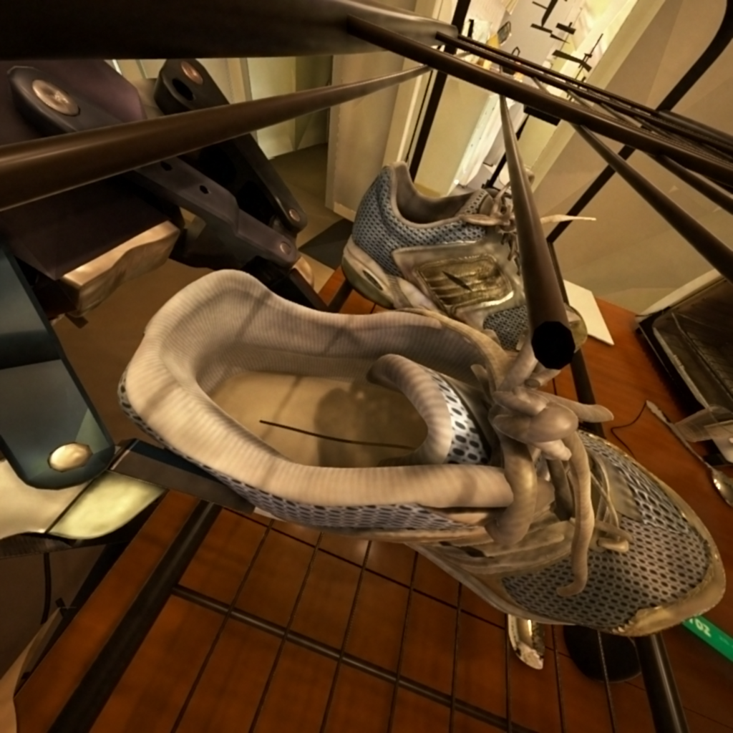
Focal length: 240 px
What's the camera's distance to the tan tablecloth near (8, 716)?
A. 32.8cm
B. 16.7cm
-> B.
What's the distance from my viewpoint to the grey trainer near (275, 391)?
A. 6.7cm
B. 13.5cm
-> B.
Distance, the black metal rack near (44, 156) to point (249, 222)?
A. 4.2cm
B. 8.6cm
-> B.
does the black metal rack near (44, 156) sit closer to the lens than point (249, 222) does
A. No
B. Yes
-> B.
Please report the distance between the lens and the silver spoon near (727, 488).
A. 81.3cm
B. 38.9cm
-> B.
What distance separates the silver spoon near (727, 488) from the tan tablecloth near (8, 716)?
A. 182.7cm
B. 87.3cm
-> B.
